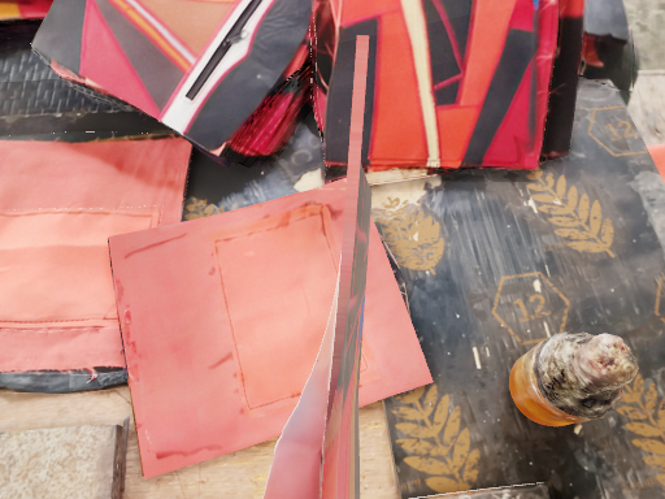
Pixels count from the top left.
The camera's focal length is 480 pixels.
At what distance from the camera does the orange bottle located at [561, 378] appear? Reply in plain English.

Around 0.332 metres.

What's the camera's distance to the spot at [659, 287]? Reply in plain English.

Somewhere near 0.456 metres.

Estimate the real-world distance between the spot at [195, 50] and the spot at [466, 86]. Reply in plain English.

I'd say 0.273 metres.

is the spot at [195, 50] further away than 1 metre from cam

No

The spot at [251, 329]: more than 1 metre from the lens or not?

No

